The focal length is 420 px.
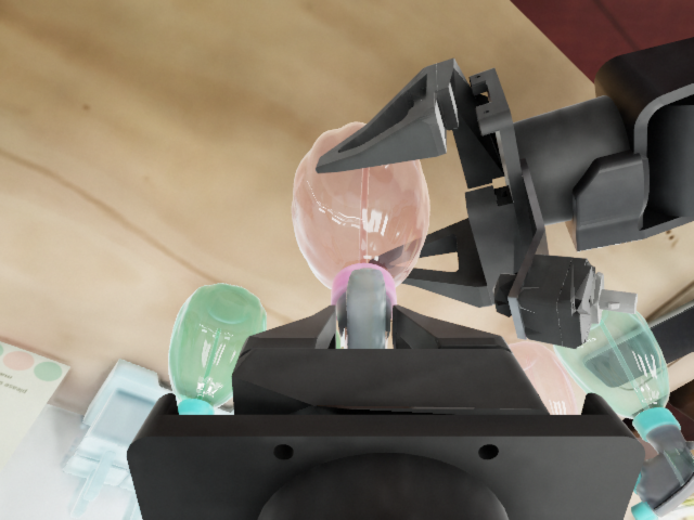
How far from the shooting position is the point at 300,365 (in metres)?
0.102

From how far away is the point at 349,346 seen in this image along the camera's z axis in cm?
15.9

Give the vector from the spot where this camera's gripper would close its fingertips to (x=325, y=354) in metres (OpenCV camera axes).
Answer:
(-0.013, -0.003, -0.083)

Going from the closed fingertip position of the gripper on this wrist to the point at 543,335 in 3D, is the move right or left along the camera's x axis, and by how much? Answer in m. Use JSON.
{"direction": "right", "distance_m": 0.066}

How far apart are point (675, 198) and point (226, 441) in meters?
0.221

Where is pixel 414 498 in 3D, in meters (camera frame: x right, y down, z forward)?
(0.012, 0.042, 0.074)

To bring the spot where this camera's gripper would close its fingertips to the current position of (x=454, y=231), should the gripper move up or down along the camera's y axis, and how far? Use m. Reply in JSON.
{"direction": "up", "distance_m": 0.045}

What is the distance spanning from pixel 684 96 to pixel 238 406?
0.200m

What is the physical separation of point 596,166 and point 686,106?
0.037m

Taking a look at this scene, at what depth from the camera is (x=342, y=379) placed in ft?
0.326

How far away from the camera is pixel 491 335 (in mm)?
114

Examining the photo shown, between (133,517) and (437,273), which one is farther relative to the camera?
(133,517)

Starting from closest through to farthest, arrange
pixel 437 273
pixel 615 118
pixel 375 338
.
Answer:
1. pixel 375 338
2. pixel 615 118
3. pixel 437 273

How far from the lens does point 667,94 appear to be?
16.7cm

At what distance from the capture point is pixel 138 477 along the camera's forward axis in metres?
0.085

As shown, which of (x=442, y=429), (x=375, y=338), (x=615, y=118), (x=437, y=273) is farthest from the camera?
(x=437, y=273)

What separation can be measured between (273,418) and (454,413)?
3.7cm

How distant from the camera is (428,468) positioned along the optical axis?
3.18 inches

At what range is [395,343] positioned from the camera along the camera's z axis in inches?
6.89

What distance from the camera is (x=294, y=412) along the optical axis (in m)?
0.097

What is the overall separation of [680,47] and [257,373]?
0.746 ft

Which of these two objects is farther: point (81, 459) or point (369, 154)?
point (81, 459)

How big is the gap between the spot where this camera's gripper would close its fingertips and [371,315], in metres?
0.029

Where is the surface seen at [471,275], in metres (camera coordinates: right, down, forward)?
(0.072, 0.009, 0.246)

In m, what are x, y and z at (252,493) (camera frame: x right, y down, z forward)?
(-0.019, 0.048, 0.087)

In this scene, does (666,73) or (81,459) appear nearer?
(666,73)

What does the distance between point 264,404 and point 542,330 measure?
0.109 metres
